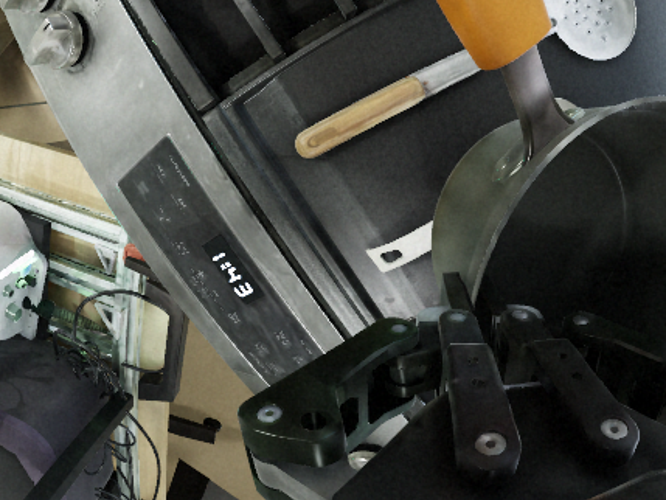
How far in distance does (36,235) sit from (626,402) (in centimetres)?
64.7

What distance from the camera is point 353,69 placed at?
0.276m

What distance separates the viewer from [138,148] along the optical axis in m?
0.323

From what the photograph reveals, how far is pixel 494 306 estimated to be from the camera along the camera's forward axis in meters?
0.130

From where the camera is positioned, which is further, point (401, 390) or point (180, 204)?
point (180, 204)

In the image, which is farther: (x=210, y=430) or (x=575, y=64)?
(x=210, y=430)

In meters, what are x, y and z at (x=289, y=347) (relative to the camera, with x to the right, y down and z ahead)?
(-0.040, 0.088, 0.376)

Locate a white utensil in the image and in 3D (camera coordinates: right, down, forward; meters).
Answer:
[410,247], at (0.056, -0.002, 0.301)

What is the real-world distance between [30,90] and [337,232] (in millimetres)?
1455

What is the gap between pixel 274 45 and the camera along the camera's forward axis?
0.265 meters

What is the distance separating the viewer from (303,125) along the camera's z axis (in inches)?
11.42

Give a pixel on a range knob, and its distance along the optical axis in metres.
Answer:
(50, 47), 0.269 metres

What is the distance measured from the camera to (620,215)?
238 mm

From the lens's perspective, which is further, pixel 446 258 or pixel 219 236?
pixel 219 236

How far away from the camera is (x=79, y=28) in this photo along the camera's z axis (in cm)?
27.5

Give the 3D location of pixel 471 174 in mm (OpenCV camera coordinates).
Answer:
(65, -35, 187)

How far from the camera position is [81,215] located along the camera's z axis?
50.6 centimetres

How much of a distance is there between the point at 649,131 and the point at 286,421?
0.686ft

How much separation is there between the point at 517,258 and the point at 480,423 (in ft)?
0.655
